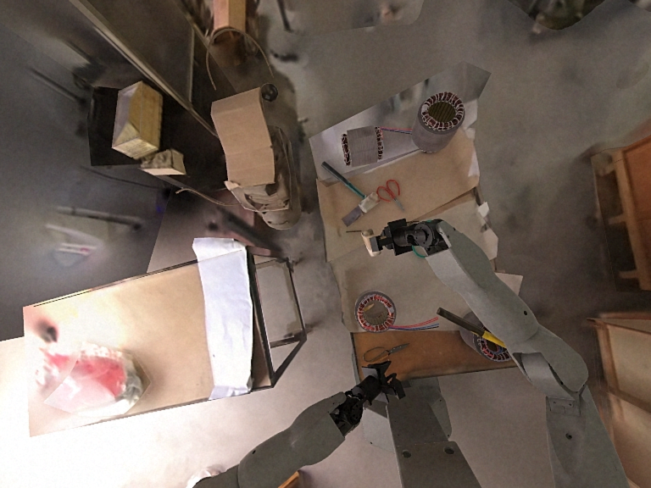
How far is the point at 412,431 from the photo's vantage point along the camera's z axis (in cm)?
85.8

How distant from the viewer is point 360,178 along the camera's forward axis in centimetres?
103.8

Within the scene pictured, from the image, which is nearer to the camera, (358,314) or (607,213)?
(358,314)

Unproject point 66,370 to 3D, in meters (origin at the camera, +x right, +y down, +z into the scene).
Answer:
(-1.253, 0.613, 1.145)

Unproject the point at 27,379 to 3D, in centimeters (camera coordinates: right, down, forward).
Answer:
(-147.3, 66.8, 117.0)

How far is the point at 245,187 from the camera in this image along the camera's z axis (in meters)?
1.298

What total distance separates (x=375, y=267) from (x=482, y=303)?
46.5 centimetres

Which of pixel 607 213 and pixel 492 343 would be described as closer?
pixel 492 343

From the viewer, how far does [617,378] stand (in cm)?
137.4

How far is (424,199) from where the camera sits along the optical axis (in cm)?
99.1

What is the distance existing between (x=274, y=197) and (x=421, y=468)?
126.9 cm

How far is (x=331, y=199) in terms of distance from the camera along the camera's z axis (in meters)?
1.046

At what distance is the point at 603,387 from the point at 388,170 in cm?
190.0

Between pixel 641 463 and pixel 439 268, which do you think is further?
pixel 641 463

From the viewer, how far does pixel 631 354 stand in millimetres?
1299

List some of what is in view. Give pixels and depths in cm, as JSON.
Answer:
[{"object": "upright stator", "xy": [445, 113], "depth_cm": 91.9}, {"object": "yellow carton", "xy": [135, 110], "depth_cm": 120.8}, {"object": "white sheet", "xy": [235, 306], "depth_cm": 105.0}, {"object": "tan-topped table", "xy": [142, 308], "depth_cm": 112.3}]

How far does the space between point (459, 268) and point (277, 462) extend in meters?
0.654

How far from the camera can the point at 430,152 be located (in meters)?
0.994
